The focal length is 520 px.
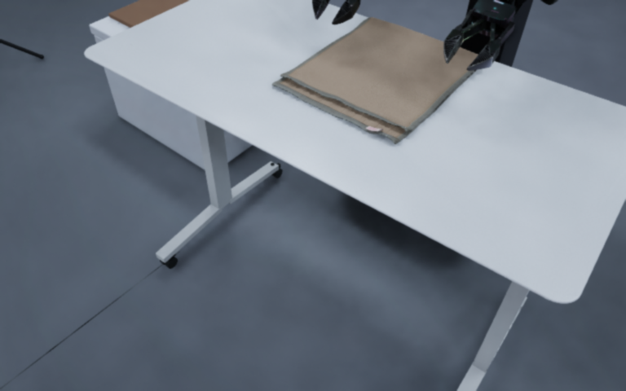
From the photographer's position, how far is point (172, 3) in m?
2.15

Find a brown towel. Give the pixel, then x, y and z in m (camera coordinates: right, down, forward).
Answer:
(381, 71), at (0.159, -0.287, 1.209)

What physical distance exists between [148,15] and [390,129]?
1.42 meters

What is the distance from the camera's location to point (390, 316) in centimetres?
167.4

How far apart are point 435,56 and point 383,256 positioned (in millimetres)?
801

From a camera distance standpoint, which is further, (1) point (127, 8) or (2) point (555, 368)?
(1) point (127, 8)

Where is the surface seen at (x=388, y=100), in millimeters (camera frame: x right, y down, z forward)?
(162, -204, 1126)

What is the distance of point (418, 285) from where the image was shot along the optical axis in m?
1.76

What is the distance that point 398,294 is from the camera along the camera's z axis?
1733mm

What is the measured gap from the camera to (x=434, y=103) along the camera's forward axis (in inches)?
44.03

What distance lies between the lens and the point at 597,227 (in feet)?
2.91

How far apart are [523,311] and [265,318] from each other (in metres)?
0.83

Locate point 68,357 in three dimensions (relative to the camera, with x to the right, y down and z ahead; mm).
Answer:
(-729, 482, 1559)

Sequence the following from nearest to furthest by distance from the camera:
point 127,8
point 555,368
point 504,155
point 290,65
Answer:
point 504,155 < point 290,65 < point 555,368 < point 127,8

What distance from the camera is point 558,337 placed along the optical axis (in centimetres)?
163.1

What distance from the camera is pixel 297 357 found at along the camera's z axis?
5.155 feet

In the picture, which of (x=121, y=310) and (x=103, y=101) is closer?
(x=121, y=310)

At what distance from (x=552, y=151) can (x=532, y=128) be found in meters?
0.07
